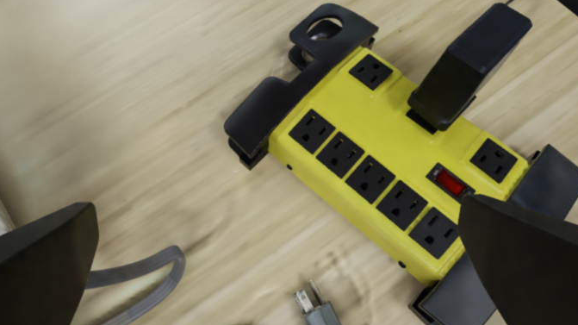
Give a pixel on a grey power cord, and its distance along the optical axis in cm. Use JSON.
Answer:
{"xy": [95, 276], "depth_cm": 25.1}

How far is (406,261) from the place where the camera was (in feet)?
1.155

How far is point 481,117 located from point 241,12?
0.792ft

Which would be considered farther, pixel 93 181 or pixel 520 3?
pixel 520 3

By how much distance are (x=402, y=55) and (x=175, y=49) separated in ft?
0.704

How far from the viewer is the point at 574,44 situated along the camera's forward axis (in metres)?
0.445

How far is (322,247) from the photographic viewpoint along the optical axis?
37.3cm

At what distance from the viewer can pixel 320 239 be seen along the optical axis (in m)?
0.375

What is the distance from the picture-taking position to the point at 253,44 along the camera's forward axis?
17.23 inches

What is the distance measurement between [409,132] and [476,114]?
0.092m

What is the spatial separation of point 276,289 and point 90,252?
272 millimetres

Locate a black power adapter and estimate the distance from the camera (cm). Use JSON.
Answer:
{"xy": [456, 79], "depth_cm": 31.4}

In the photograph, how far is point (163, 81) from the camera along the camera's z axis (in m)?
0.421

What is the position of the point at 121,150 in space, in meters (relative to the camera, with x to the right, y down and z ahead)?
(-0.148, -0.011, 0.396)

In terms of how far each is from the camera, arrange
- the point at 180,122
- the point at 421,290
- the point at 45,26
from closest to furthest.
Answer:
1. the point at 421,290
2. the point at 180,122
3. the point at 45,26

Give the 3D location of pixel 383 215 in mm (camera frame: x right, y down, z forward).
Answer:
(67, 38, 343)

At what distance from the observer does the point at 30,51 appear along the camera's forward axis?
0.429 m

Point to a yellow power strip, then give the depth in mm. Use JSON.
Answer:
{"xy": [358, 148], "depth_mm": 354}

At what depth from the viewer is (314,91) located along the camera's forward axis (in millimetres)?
372

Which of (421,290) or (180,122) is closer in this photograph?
(421,290)
